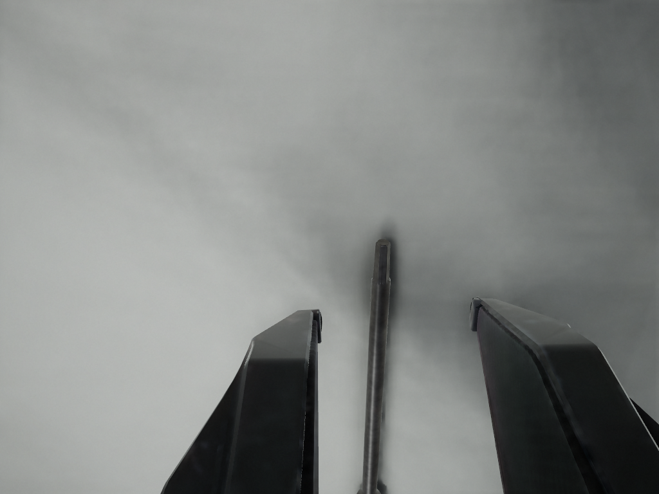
Need depth of the spot at column 419, row 264 from the camera. Use cm. Tell me briefly.
Answer: Close to 12.0 centimeters.
Guess how far the spot at column 87, row 253 is from the lens. Use cm. Tell me briefly.
Answer: 11.8 centimeters or so.
So how far away from us is the spot at column 58, row 190 in this picture? Use cm. Tell me briefly.
Answer: About 11.0 centimeters.
